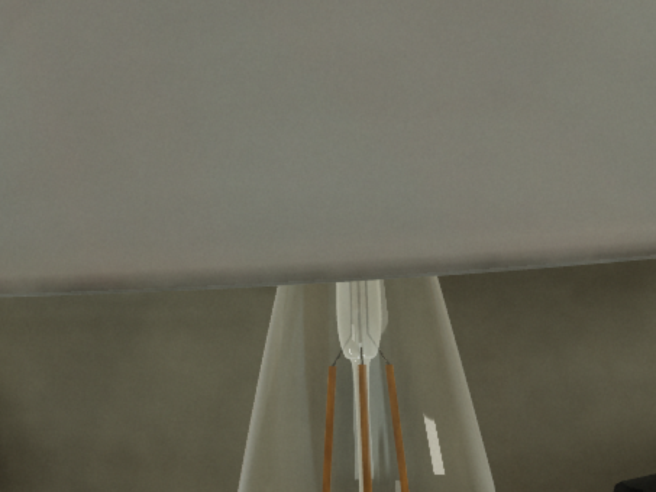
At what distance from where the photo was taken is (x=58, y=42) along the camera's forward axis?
53 millimetres

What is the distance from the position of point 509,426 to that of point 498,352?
2.3 centimetres

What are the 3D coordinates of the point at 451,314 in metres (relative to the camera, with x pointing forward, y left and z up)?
(0.160, -0.036, -0.020)

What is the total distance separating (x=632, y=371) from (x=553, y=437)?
3.2 centimetres

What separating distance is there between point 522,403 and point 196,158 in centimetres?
13.8

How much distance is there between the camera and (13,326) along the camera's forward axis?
0.17 metres

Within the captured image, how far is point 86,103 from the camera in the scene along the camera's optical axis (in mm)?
53

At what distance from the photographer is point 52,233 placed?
0.171 feet

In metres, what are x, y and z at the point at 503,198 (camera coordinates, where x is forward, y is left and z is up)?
(0.048, -0.016, 0.004)

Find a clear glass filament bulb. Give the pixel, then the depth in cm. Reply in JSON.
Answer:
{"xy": [339, 372], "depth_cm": 11.4}

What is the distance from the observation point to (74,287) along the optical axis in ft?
0.17

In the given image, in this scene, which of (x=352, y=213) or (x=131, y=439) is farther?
(x=131, y=439)

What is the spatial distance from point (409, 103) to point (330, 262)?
0.02 meters

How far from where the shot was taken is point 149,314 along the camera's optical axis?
16.9cm

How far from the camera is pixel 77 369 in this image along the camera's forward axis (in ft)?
0.56

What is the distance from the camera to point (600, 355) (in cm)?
15.5

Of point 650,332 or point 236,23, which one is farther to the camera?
point 650,332
